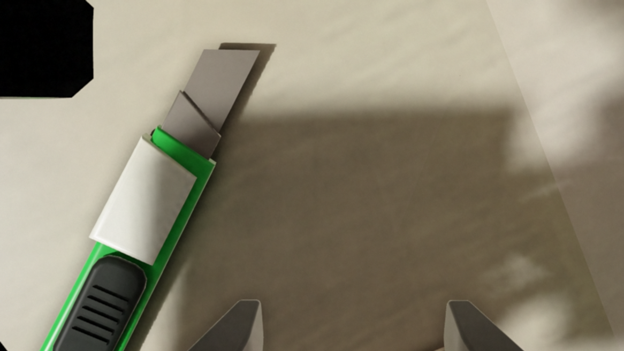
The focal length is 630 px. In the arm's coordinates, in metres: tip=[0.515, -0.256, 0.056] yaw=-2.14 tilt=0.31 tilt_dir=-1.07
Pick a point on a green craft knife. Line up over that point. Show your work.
Green craft knife: pixel (123, 259)
Where the gripper would land: (332, 274)
Error right in the image ≈ -0.047 m
Error up in the image ≈ 0.009 m
Image right, in the arm's axes = (cos(yaw), sin(yaw)) = (cos(-2.14), sin(-2.14)) = (-0.539, -0.842)
Image up, in the arm's axes = (-sin(yaw), cos(yaw)) = (0.842, -0.539)
Move = error right × image right + error up × image up = -0.047 × (-0.539, -0.842) + 0.009 × (0.842, -0.539) = (0.033, 0.035) m
New position = tip + move = (0.515, -0.256) + (0.033, 0.035) = (0.548, -0.221) m
Length of the move = √(0.033² + 0.035²) = 0.048 m
Lined up already (within 0.02 m)? 0.048 ≥ 0.02, so no
